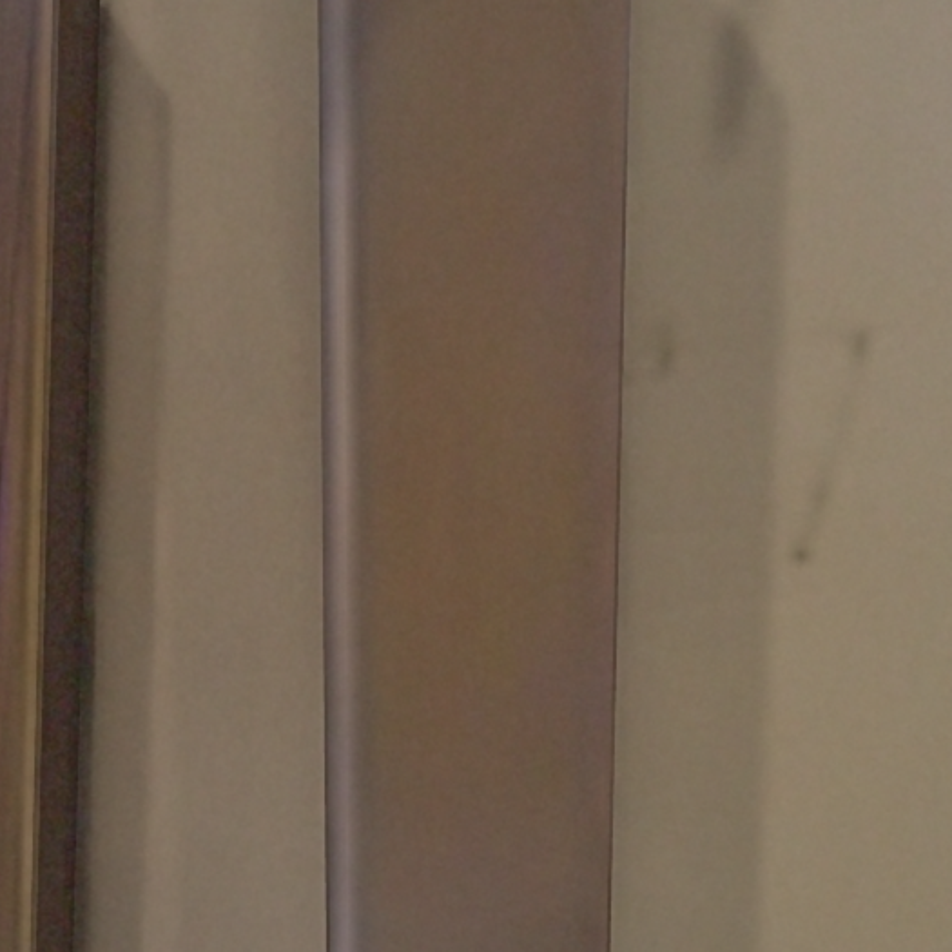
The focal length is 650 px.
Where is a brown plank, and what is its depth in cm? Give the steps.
Position in the image: (432, 254)
Endpoints: (323, 496), (620, 496)
Size in the image = 620 - 323 = 297 px
Actual size ~ 5.1 cm
Distance from the camera = focal length * actual size / size in the image = 650 * 5.1 / 297 = 11.2 cm
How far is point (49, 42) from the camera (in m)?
0.143
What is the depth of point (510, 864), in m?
0.116
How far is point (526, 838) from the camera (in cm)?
11.6
